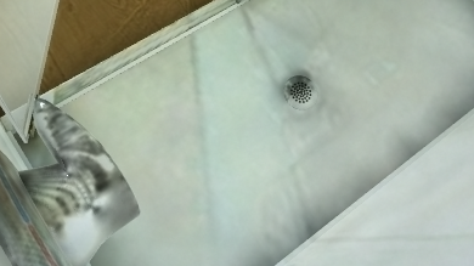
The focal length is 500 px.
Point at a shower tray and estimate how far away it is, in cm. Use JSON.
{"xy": [378, 56], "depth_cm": 159.6}
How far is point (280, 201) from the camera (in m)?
1.399
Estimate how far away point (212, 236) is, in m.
1.337
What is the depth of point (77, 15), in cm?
147.5
